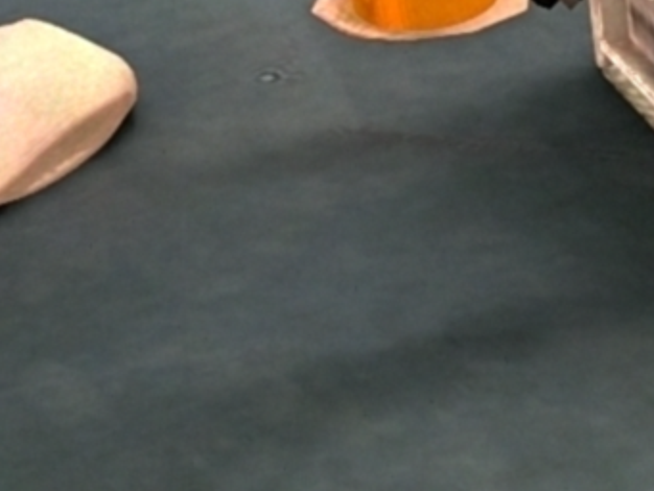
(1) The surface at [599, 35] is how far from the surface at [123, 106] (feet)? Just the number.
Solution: 0.7
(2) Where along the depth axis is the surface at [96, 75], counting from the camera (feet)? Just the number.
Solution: 4.3
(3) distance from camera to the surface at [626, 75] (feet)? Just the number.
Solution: 4.3
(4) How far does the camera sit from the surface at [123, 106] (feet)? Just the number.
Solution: 4.3
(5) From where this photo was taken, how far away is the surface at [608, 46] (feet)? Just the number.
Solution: 4.3
